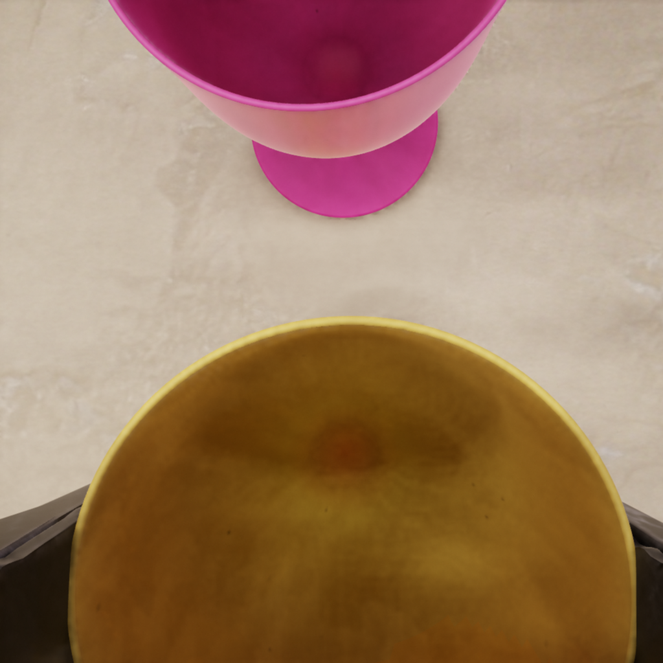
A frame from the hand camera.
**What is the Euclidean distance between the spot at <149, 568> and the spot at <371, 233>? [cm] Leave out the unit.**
18.4

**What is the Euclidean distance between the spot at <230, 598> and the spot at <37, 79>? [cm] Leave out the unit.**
23.6

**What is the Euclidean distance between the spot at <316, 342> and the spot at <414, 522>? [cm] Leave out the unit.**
6.1

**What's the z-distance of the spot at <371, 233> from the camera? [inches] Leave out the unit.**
11.5

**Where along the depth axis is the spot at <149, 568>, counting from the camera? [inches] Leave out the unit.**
5.4

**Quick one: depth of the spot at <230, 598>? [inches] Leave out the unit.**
6.4

